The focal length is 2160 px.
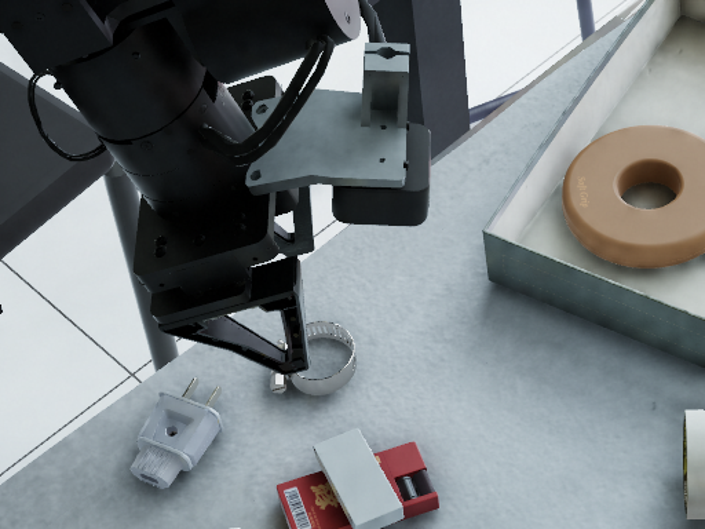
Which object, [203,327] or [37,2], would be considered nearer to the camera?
[37,2]

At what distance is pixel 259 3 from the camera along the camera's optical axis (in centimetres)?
85.7

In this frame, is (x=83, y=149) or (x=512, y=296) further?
(x=83, y=149)

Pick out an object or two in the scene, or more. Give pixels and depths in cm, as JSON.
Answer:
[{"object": "brown ring", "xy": [609, 214], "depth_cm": 108.6}, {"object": "white block", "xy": [343, 466], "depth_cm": 100.3}, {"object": "steel hose clamp", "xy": [333, 379], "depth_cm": 105.2}, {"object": "white electric plug", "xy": [164, 437], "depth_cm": 103.1}]

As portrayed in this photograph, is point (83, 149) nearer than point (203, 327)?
No

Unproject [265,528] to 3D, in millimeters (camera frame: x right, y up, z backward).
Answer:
(-41, -123, -1011)

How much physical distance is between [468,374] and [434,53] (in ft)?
1.094

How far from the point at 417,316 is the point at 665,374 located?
0.128m

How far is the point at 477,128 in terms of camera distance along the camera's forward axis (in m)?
1.166

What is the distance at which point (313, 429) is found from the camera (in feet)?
3.430

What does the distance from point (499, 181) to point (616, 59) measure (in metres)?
0.090

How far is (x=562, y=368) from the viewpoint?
41.53 inches

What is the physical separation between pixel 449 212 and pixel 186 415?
0.188 metres

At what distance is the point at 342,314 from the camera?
1090mm

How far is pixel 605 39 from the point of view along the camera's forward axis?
1199 mm

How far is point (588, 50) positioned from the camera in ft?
3.920

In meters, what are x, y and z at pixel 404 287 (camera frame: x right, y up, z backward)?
(0.026, -0.012, -1.098)

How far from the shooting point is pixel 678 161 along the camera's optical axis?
1103 millimetres
